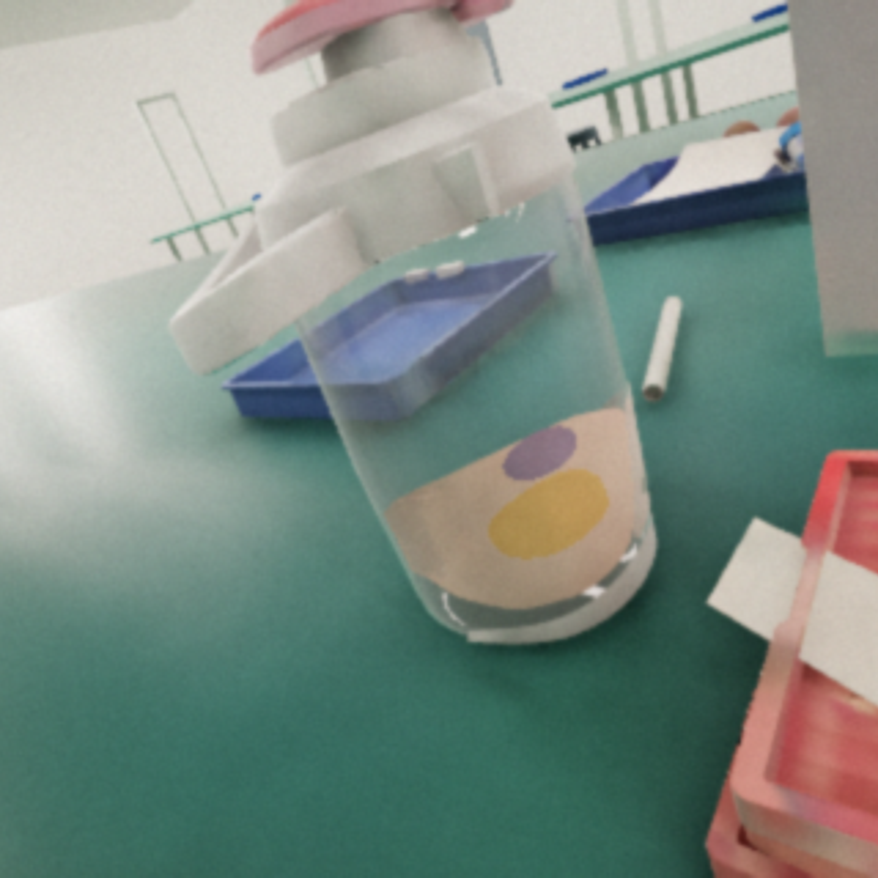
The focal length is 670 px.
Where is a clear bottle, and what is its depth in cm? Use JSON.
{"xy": [454, 432], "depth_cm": 15.4}
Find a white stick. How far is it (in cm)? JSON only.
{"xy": [657, 374], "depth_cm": 28.4}
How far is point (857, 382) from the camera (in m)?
0.25
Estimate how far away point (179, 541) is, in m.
0.32
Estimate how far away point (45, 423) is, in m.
0.66
